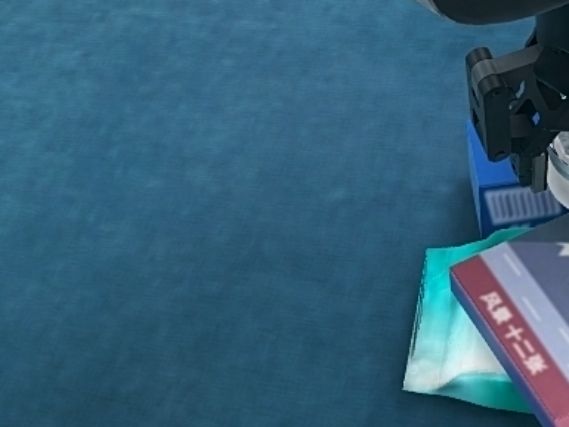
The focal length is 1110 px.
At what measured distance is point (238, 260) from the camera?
649 mm

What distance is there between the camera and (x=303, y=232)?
65.5 centimetres

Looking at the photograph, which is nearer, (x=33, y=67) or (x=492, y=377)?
(x=492, y=377)

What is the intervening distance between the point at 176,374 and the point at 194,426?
0.036 meters

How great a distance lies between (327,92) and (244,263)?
0.153 meters

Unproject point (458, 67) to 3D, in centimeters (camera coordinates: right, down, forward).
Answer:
(11.6, -9.8, 73.4)

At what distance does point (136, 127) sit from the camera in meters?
0.747

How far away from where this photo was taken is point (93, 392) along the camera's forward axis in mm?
601

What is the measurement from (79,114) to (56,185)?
0.224 ft

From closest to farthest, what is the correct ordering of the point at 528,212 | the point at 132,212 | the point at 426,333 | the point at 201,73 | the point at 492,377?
the point at 492,377 < the point at 426,333 < the point at 528,212 < the point at 132,212 < the point at 201,73

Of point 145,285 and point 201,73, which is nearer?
point 145,285

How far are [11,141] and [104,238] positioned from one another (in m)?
0.127

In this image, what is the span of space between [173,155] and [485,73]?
28.3cm

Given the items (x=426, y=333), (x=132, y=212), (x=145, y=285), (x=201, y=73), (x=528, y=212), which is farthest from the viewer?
(x=201, y=73)

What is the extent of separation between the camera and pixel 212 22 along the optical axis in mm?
814

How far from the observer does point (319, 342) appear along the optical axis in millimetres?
598

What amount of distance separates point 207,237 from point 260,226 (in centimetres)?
3.3

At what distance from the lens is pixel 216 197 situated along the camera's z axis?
68.8 cm

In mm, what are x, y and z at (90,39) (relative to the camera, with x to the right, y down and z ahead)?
(-144, -129, 826)

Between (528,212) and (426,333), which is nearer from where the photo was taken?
(426,333)

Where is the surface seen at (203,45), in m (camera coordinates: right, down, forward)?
(-0.058, -0.121, 0.798)

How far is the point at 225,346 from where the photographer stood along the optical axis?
60.7 cm

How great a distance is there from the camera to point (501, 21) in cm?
33.5
